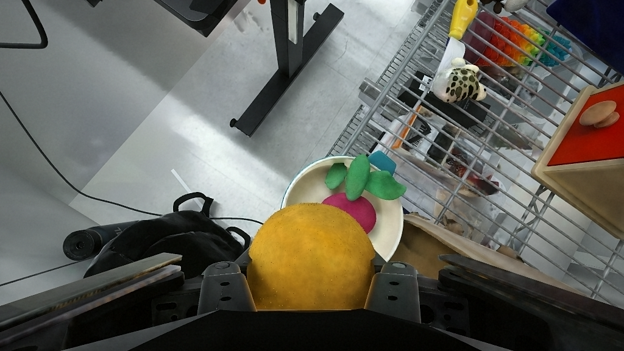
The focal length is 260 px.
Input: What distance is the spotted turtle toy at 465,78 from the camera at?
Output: 31.2 cm
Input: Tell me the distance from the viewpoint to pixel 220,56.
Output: 107.0 cm
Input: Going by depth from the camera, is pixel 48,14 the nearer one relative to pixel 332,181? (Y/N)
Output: N
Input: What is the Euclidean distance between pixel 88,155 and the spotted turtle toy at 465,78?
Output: 125.6 cm
